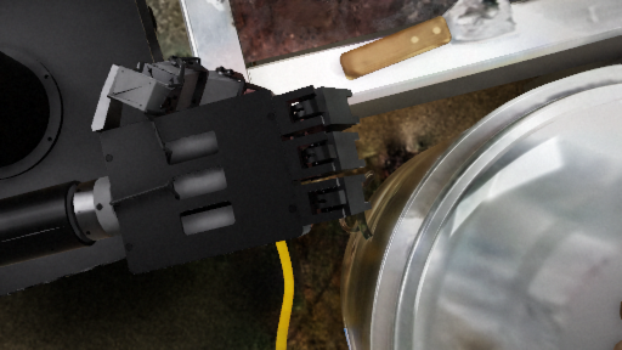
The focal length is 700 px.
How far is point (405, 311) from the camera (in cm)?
68.9
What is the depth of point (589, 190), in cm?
68.4
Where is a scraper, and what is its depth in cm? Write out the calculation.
Position in the image: (479, 20)
Edge pixels: (339, 58), (512, 10)
Apparent size = sqrt((512 - 339)^2 + (58 - 10)^2) = 180 px
True size: about 18.5 cm
Distance from the camera = focal length * true size / apparent size = 700 * 18.5 / 180 = 71.9 cm
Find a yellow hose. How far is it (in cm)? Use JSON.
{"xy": [287, 266], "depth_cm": 134.5}
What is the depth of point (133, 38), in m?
1.076
